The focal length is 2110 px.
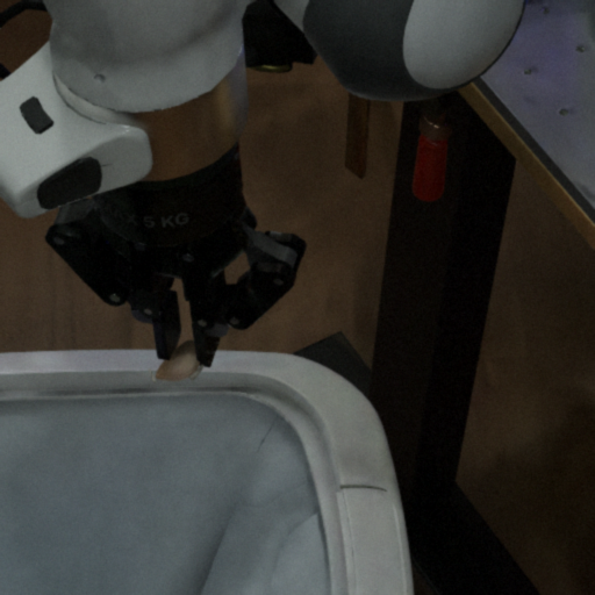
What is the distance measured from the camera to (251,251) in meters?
1.05

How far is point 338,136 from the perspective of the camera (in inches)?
89.45

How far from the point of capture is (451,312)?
64.26 inches

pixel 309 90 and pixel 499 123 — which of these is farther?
pixel 309 90

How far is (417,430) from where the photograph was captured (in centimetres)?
176.1

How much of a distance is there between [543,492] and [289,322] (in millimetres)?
308

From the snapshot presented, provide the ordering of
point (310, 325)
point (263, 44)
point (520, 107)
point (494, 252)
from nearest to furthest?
1. point (263, 44)
2. point (520, 107)
3. point (494, 252)
4. point (310, 325)

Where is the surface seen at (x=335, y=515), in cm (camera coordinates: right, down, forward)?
(2.4, 13.6, 132.0)

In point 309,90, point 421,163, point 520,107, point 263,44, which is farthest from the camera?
point 309,90

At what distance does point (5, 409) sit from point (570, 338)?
867 mm

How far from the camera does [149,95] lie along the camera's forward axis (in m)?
0.93

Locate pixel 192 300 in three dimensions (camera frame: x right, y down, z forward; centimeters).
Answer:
(-5.4, 0.1, 107.5)

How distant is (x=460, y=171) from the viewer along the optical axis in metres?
1.49

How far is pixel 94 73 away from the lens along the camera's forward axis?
3.046ft

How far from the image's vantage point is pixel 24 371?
4.450 ft

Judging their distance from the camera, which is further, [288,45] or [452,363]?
[452,363]

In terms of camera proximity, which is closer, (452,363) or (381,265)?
(452,363)

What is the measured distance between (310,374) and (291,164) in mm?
893

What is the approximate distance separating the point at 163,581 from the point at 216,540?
57 millimetres

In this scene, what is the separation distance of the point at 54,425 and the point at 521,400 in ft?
2.52

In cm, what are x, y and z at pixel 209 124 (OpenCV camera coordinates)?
(-4.0, -7.8, 95.7)

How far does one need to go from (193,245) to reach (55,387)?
1.159 feet

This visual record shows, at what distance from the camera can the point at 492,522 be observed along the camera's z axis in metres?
1.99
